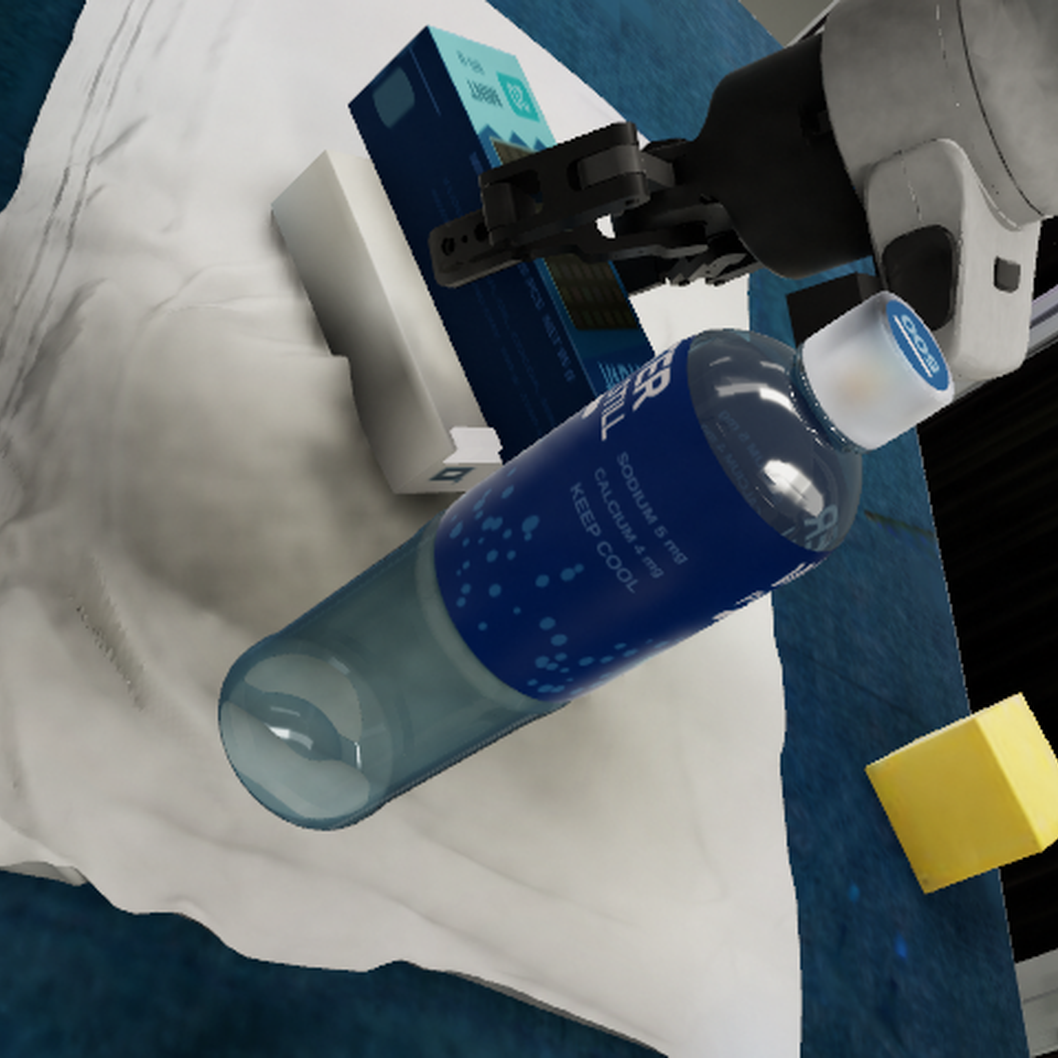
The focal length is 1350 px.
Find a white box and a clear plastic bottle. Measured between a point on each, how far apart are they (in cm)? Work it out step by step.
White box: pixel (375, 320), depth: about 51.1 cm
Clear plastic bottle: pixel (342, 715), depth: about 37.1 cm
Difference across the image: about 13.2 cm
Depth difference = 51.1 - 37.1 = 14.0 cm
Distance = sqrt(difference across the image^2 + depth difference^2) = sqrt(13.2^2 + 14.0^2) = 19.2 cm
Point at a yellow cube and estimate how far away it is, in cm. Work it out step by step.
Position in the image: (962, 781)
Edge pixels: (897, 834), (1055, 758)
Size in the image = sqrt((1055 - 897)^2 + (834 - 758)^2) = 175 px
Real size: about 9.4 cm
Distance from the camera = focal length * real size / size in the image = 1350 * 9.4 / 175 = 72.5 cm
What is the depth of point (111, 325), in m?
0.44
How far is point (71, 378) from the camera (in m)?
0.42
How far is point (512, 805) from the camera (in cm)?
48.7
